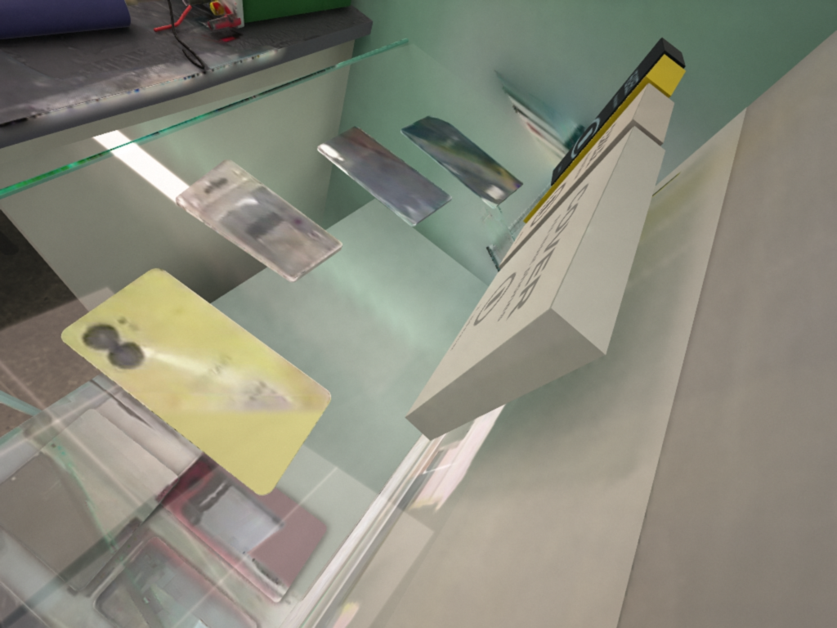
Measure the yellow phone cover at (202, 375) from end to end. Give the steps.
Physical span ~ 17.0 cm
Edge pixels: (104, 301), (300, 448)
Span in pixels = sqrt((300 - 104)**2 + (448 - 301)**2) = 245 px
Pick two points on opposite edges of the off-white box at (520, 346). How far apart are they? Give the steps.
Physical span ~ 20.0 cm
Edge pixels: (436, 438), (648, 209)
Span in pixels = sqrt((648 - 436)**2 + (438 - 209)**2) = 312 px
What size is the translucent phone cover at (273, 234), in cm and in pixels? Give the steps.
Physical span ~ 13.2 cm
Edge pixels: (199, 179), (317, 266)
Span in pixels = sqrt((317 - 199)**2 + (266 - 179)**2) = 147 px
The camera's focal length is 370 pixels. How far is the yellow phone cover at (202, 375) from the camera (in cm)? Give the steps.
Distance from the camera = focal length * physical span / span in pixels = 370 * 17.0 / 245 = 25.7 cm
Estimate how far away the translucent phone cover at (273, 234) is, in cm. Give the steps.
Distance from the camera = focal length * physical span / span in pixels = 370 * 13.2 / 147 = 33.2 cm
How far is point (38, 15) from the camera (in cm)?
34.4
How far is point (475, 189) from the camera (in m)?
0.464
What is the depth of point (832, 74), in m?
0.293
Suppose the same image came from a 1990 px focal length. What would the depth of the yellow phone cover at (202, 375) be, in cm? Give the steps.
Distance from the camera = focal length * physical span / span in pixels = 1990 * 17.0 / 245 = 138.1 cm
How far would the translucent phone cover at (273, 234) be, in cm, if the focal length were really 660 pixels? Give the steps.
Distance from the camera = focal length * physical span / span in pixels = 660 * 13.2 / 147 = 59.3 cm
